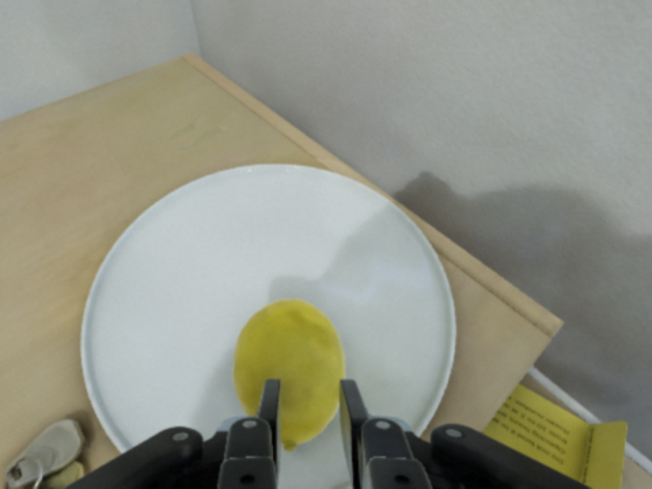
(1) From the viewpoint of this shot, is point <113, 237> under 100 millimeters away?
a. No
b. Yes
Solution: a. No
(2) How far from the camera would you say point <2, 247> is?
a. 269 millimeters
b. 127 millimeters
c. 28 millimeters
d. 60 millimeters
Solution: a. 269 millimeters
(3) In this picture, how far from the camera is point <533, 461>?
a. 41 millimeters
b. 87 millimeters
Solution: b. 87 millimeters
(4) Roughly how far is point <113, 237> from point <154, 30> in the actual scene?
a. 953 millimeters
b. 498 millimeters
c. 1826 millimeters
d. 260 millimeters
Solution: b. 498 millimeters
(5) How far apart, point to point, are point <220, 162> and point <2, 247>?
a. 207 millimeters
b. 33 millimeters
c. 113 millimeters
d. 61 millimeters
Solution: a. 207 millimeters
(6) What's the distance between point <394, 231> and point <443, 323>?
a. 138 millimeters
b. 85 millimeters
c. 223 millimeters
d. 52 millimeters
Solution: b. 85 millimeters
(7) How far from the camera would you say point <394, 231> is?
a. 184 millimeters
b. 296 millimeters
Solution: b. 296 millimeters
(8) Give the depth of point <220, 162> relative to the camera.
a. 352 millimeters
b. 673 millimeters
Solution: a. 352 millimeters
